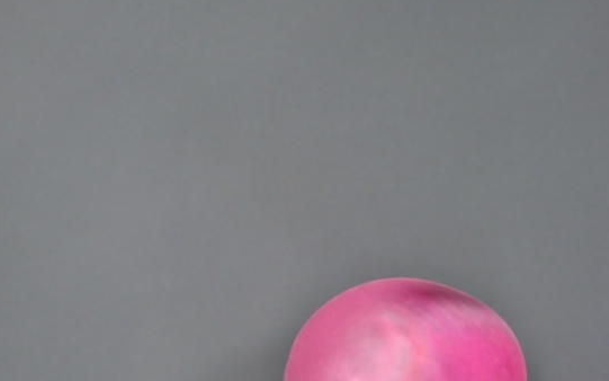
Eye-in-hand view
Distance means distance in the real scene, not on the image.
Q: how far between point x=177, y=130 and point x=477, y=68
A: 13.2 centimetres.
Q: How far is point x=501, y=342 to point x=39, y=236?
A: 17.4 centimetres.
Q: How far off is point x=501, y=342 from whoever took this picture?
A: 22.3 centimetres.
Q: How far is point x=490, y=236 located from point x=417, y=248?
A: 3.0 centimetres.
